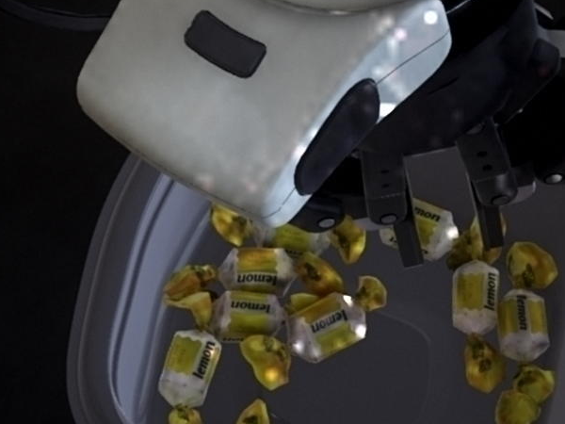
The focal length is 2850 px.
Query: The point at [393, 103] and the point at [492, 375]: how much farther off is the second one? Tell me briefly.
Result: 22.1cm, approximately.
Query: The point at [442, 106] and the sweet at [482, 374]: how much farther off is the second one? Tell me briefly.
Result: 18.0cm, approximately.
Query: The point at [195, 143] and the point at [5, 301]: how much farther off is the second one? Tell me briefly.
Result: 24.0cm, approximately.
Query: i need the depth for the point at [23, 27]
Tell me briefly.
Result: Depth: 98.4cm.
Query: what is distance of the point at [35, 171] to the camera
Tell me briefly.
Result: 95.6cm or so.
